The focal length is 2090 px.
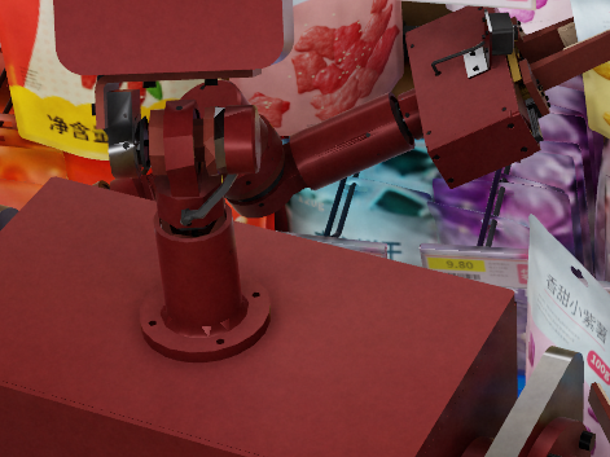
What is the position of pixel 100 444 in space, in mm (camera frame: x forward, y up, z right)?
(1061, -108, -102)

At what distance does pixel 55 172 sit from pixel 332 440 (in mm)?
923

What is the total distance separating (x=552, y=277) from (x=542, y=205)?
0.36 meters

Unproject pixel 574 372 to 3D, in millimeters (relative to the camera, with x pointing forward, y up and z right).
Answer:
(1089, -75, 140)

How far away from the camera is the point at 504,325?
1092 millimetres

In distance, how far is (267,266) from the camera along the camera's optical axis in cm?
112.9

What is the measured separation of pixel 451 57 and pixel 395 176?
33.2cm

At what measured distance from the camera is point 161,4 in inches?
38.85

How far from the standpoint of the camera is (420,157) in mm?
1855

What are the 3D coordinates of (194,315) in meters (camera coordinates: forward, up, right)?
(1.070, -0.044, -0.056)

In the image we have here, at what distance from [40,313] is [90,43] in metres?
0.18

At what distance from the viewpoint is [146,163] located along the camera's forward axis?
3.387ft

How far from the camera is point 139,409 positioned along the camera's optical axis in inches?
41.23

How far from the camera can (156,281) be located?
1.12 meters

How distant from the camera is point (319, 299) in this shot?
43.45 inches

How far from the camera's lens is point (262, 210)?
1.59 metres
